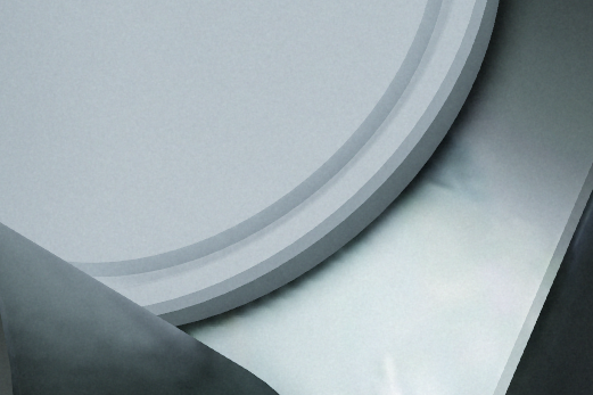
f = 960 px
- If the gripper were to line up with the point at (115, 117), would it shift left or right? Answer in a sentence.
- I'd say left.
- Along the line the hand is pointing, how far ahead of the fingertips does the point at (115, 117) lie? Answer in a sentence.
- I'd say 0.237 m.
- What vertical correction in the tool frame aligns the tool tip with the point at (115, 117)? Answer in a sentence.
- That's 0.110 m down, gripper frame.
